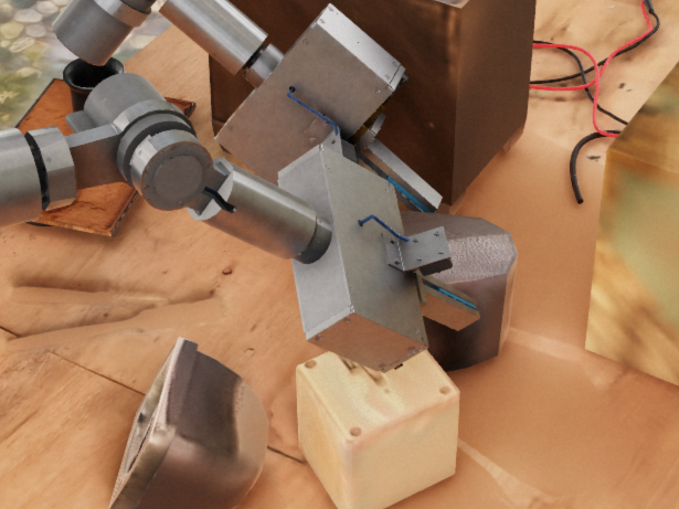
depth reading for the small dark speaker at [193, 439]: 1.18 m
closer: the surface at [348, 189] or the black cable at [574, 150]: the surface at [348, 189]
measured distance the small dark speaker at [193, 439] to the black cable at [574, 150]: 0.56 m
